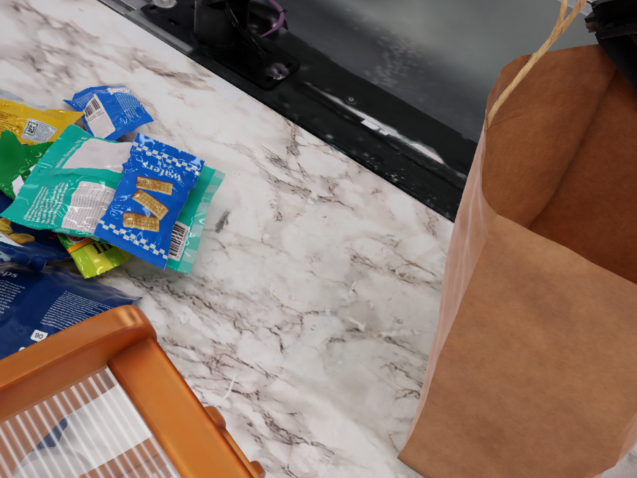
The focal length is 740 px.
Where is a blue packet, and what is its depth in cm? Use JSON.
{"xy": [144, 217], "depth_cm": 63.8}
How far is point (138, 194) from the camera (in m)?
0.64
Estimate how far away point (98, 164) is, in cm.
66.5
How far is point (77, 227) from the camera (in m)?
0.63
